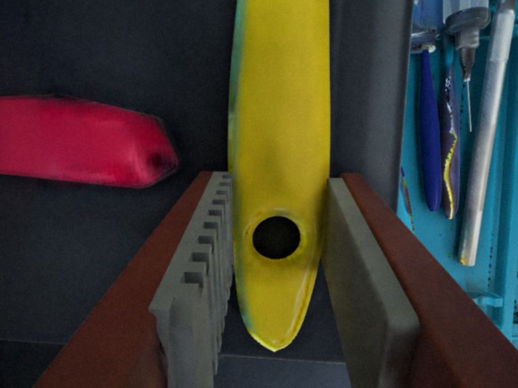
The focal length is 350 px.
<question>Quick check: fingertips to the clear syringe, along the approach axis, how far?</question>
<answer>0.104m</answer>
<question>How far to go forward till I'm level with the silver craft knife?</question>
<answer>0.092m</answer>
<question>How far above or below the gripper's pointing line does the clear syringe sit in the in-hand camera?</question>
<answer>up 0.039m</answer>
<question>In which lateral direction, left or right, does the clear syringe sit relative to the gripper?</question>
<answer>right</answer>
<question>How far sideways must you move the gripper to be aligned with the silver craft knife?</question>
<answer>right 0.096m</answer>
